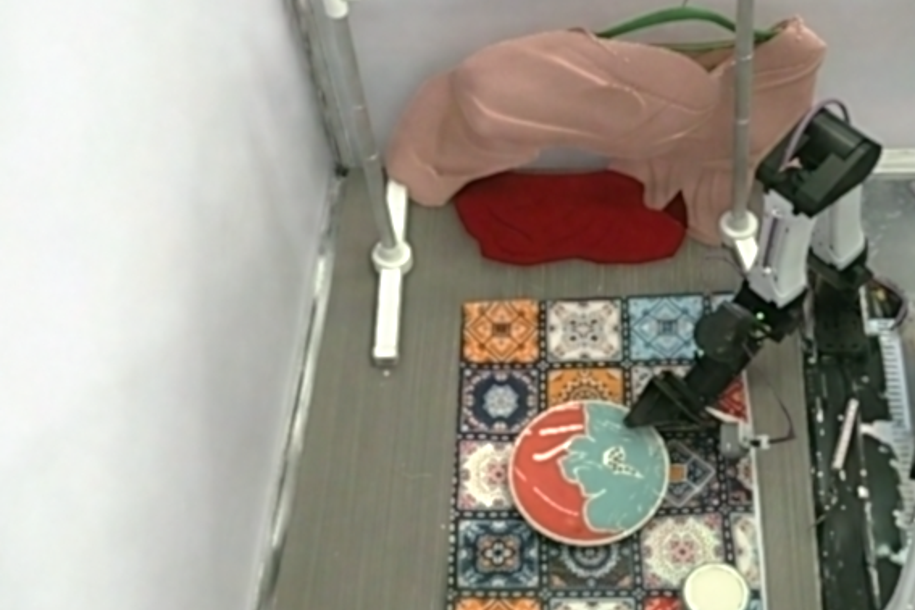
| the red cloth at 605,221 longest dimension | 0.4 m |
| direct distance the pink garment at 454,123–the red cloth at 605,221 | 0.3 m |
